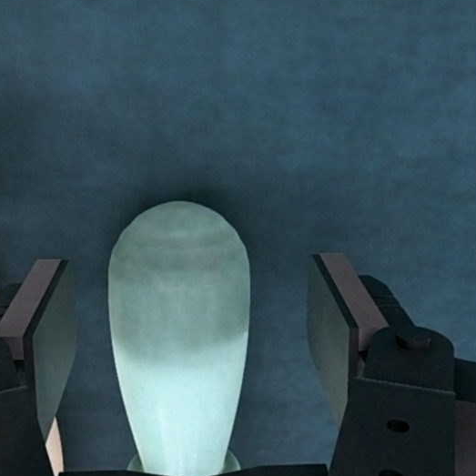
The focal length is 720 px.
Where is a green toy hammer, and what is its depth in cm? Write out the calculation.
Location: (165, 328)
Edge pixels: (112, 340), (247, 340)
Size in pixels = 247 - 112 = 135 px
Real size ~ 2.9 cm
Depth = focal length * real size / size in pixels = 720 * 2.9 / 135 = 15.5 cm
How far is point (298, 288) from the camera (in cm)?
18.2
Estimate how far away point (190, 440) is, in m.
0.154
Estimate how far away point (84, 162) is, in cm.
16.6
